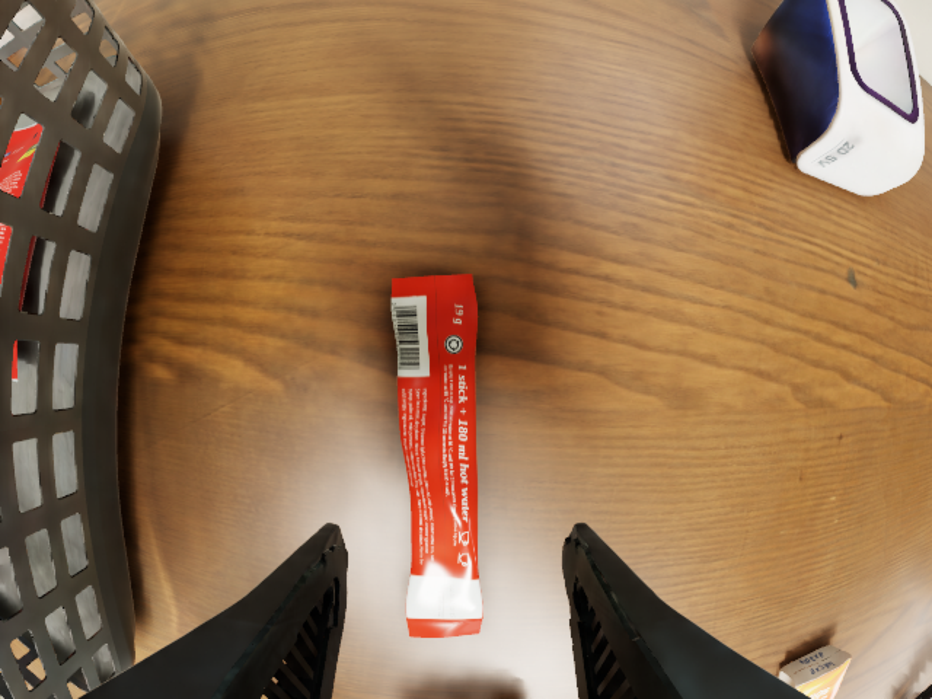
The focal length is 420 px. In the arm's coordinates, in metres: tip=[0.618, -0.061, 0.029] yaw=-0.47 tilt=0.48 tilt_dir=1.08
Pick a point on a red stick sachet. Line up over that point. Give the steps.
Red stick sachet: at (428, 401)
Going straight down, the gripper lands at: (459, 486)
Gap right in the image: about -0.011 m
Gap up in the image: about 0.031 m
Image right, in the arm's axes = (cos(yaw), sin(yaw)) = (cos(-0.47), sin(-0.47)) = (0.892, -0.453)
Image up, in the arm's axes = (-sin(yaw), cos(yaw)) = (0.453, 0.892)
Move = gap right * image right + gap up * image up = -0.011 * (0.892, -0.453) + 0.031 * (0.453, 0.892) = (0.004, 0.033) m
New position = tip + move = (0.618, -0.061) + (0.004, 0.033) = (0.622, -0.028) m
Distance to move = sqrt(0.004^2 + 0.033^2) = 0.033 m
Already lined up (within 0.02 m)? 0.033 >= 0.02, so no
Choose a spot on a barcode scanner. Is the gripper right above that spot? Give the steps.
Barcode scanner: at (836, 99)
Going straight down, the gripper lands at: (459, 486)
Gap right in the image: about 0.181 m
Gap up in the image: about 0.169 m
Image right, in the arm's axes = (cos(yaw), sin(yaw)) = (cos(-0.47), sin(-0.47)) = (0.892, -0.453)
Image up, in the arm's axes = (-sin(yaw), cos(yaw)) = (0.453, 0.892)
Move = gap right * image right + gap up * image up = 0.181 * (0.892, -0.453) + 0.169 * (0.453, 0.892) = (0.238, 0.069) m
New position = tip + move = (0.618, -0.061) + (0.238, 0.069) = (0.856, 0.008) m
Distance to move = sqrt(0.238^2 + 0.069^2) = 0.248 m
Lined up (within 0.02 m)? 0.248 >= 0.02, so no
